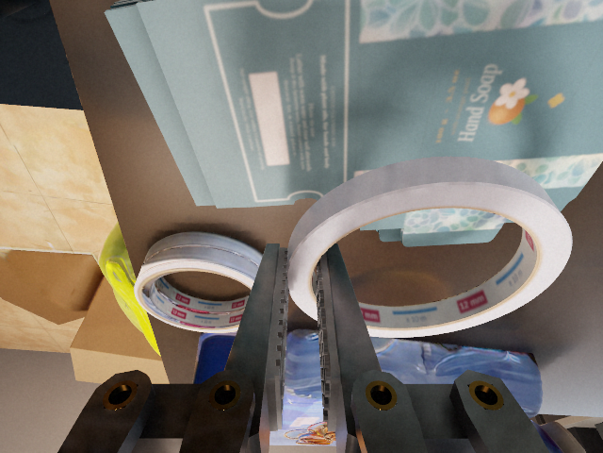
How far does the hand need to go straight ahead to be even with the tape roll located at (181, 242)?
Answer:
72 mm
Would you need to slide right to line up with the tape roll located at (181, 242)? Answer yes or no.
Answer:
no
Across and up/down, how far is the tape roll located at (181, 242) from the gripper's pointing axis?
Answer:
left by 75 mm, then down by 30 mm
